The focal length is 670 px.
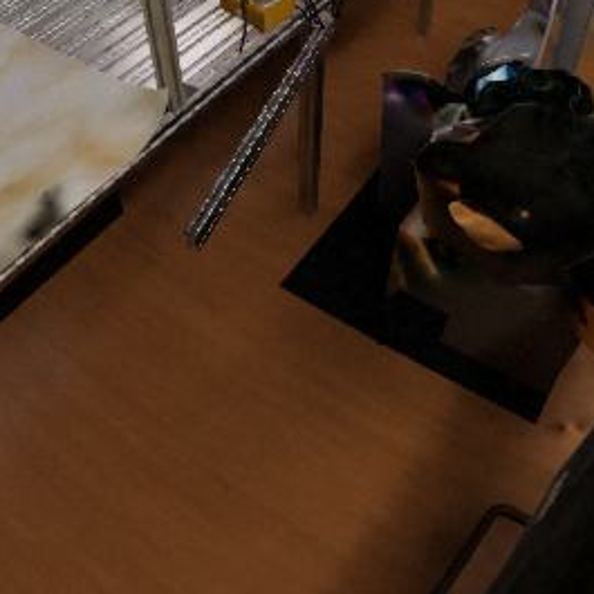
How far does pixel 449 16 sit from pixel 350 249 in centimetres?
123.0

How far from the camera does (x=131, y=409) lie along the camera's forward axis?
149.2 cm

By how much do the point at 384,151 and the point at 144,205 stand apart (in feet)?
2.234

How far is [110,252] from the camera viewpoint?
1.739 m

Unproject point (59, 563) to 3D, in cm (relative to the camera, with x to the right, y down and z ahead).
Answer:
(-47.1, 57.8, 128.0)

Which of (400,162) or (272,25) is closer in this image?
(272,25)

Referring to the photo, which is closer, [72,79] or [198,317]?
[72,79]

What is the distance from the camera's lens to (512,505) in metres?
1.374

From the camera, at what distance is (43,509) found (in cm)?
134.3

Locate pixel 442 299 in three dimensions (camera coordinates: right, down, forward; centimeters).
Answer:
(32.2, 1.2, 147.8)

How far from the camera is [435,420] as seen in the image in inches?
58.72

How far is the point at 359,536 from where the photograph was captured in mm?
1343

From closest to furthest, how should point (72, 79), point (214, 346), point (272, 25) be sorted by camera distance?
point (72, 79)
point (272, 25)
point (214, 346)

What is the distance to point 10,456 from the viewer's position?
1405mm

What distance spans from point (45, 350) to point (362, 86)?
131.3cm

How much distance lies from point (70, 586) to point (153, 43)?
3.499 feet

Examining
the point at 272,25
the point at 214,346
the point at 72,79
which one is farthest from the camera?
the point at 214,346

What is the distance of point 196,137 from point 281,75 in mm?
410

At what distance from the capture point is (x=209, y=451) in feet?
4.736

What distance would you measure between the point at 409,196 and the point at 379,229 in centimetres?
12.2

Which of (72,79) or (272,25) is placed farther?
(272,25)

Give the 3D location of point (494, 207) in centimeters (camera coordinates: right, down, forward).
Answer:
(35.3, -14.9, 116.1)

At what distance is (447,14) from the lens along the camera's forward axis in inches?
94.66
